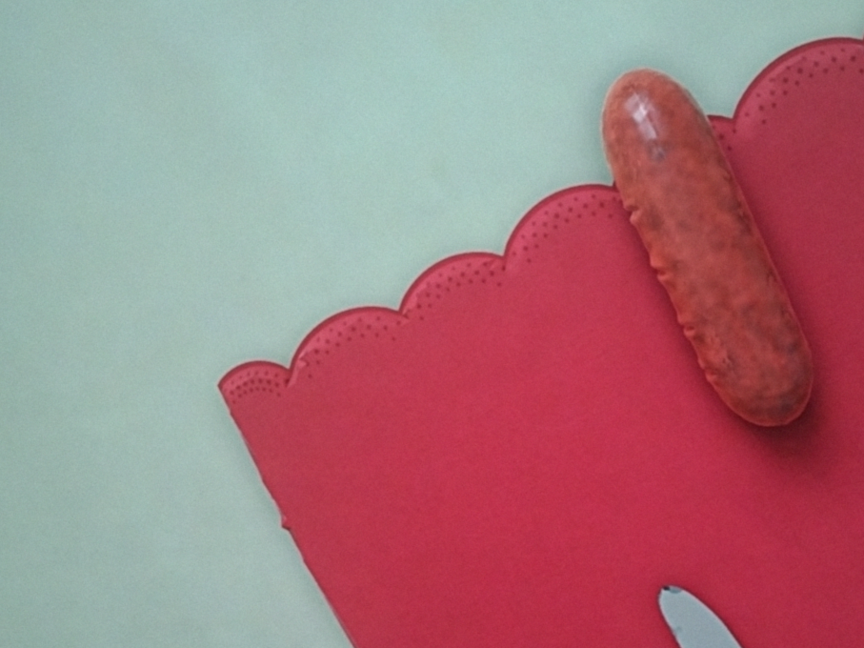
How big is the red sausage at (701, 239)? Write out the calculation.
True span ≈ 9.4 cm
Edges: (624, 72), (786, 423)
Apparent span = √((786 - 624)² + (423 - 72)²) = 387 px
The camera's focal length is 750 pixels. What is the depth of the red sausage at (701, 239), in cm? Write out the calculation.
Depth = focal length · true span / apparent span = 750 · 9.4 / 387 = 18.2 cm
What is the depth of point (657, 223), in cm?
17.9
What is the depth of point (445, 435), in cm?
22.1
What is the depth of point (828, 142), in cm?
19.5
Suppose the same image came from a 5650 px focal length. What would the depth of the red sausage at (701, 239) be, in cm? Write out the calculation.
Depth = focal length · true span / apparent span = 5650 · 9.4 / 387 = 137.2 cm
